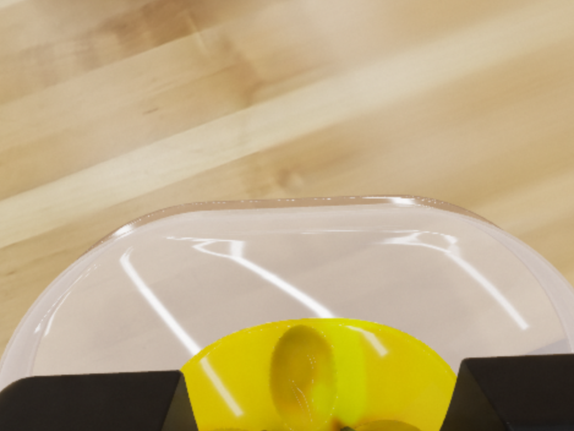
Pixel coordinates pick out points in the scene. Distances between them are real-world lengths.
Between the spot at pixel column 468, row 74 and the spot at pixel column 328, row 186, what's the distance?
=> Around 0.109 meters
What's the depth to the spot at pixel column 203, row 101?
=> Around 0.261 meters
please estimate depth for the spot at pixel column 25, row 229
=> Around 0.267 meters
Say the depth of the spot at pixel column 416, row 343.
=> Around 0.149 meters
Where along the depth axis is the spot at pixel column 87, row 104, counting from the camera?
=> Around 0.260 meters
